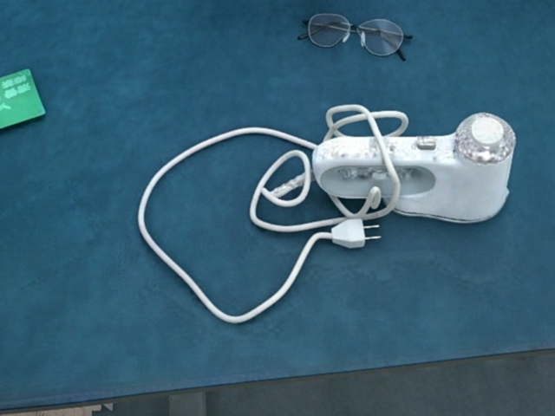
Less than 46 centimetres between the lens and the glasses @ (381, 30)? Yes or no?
no
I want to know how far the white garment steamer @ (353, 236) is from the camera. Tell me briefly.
Maybe 66.8 centimetres.
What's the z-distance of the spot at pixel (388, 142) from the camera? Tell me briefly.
I'd estimate 63.5 centimetres.
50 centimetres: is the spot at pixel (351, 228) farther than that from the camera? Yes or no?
yes
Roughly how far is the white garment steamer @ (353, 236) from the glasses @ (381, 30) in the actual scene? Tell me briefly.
I'd say 28.7 centimetres.
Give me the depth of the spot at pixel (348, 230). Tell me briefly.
Around 67.2 centimetres.
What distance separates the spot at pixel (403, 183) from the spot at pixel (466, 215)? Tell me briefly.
approx 7.3 centimetres
